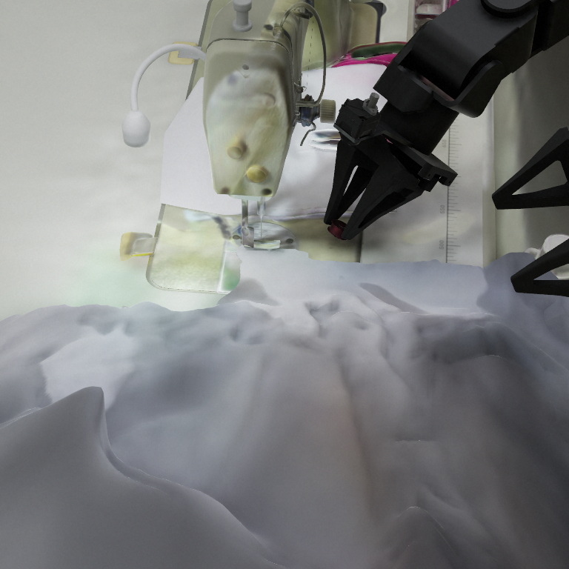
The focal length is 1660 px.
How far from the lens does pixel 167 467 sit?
1.226 metres

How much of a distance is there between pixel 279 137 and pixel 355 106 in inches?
2.61

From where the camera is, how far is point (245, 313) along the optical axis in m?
1.357

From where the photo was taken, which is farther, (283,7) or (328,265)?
(328,265)

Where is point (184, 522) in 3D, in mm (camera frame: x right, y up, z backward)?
(-70, -165, -1149)

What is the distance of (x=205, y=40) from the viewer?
1710mm

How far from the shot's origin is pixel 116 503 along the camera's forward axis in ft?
3.785

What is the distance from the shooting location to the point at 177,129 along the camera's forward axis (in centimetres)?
158.9

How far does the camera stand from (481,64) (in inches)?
54.63

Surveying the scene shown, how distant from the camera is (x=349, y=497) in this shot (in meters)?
1.206

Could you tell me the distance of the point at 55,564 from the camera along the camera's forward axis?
1136 mm

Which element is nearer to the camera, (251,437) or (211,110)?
(251,437)

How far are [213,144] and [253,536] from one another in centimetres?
35.6

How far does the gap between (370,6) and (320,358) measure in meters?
0.577

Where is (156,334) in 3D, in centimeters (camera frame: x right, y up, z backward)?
(-10.3, -4.0, -133.3)

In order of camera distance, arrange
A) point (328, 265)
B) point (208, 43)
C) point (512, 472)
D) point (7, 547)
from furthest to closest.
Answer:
point (328, 265)
point (208, 43)
point (512, 472)
point (7, 547)

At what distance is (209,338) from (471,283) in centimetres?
24.7

